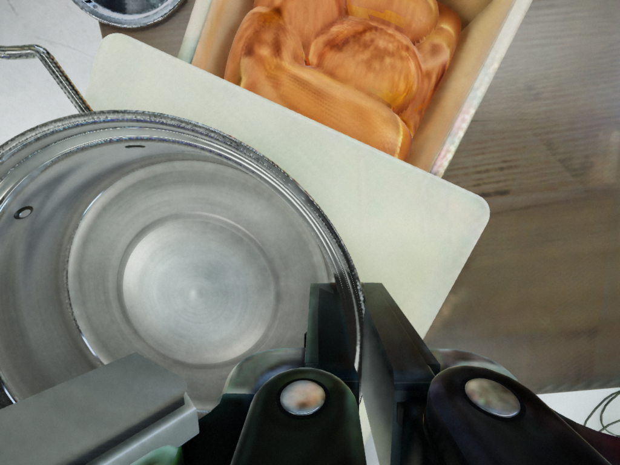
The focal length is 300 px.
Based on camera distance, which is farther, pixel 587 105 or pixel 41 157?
pixel 587 105

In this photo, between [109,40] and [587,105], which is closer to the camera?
[109,40]

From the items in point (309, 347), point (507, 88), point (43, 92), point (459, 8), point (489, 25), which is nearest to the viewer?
point (309, 347)

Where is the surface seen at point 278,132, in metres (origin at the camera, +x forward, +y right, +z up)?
(0.102, -0.011, 0.034)

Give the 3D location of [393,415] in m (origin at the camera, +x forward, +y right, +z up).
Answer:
(0.040, 0.011, -0.025)

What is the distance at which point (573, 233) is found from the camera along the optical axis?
21.8cm

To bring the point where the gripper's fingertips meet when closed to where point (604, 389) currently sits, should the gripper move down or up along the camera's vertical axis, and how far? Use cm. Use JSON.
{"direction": "down", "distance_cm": 51.6}

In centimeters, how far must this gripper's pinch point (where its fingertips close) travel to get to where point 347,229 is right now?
3.9

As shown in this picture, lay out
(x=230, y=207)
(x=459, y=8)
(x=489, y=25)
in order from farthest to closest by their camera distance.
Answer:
(x=459, y=8) > (x=489, y=25) > (x=230, y=207)

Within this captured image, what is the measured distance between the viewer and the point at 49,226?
84 mm

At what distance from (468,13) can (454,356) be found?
169mm

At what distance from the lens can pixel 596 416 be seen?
40.70 inches

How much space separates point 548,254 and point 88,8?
36.2 centimetres

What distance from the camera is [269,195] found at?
88mm

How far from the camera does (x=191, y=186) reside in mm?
88

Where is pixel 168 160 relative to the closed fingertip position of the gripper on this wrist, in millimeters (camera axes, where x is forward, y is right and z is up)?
(8, -51, 44)

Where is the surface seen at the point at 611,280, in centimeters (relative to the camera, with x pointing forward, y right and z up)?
(22.4, 22.9, -3.6)

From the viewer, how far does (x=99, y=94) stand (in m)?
0.10

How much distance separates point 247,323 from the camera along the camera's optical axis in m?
0.10

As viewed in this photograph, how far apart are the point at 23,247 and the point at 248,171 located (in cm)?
6.7

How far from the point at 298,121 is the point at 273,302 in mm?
61

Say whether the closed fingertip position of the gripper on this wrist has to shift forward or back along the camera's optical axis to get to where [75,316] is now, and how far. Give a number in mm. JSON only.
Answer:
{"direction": "forward", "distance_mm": 19}

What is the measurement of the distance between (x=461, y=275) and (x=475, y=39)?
0.16 m

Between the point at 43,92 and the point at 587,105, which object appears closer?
the point at 587,105

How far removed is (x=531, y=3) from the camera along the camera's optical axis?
191 millimetres

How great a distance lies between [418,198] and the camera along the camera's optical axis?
106mm

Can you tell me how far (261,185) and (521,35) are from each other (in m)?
0.22
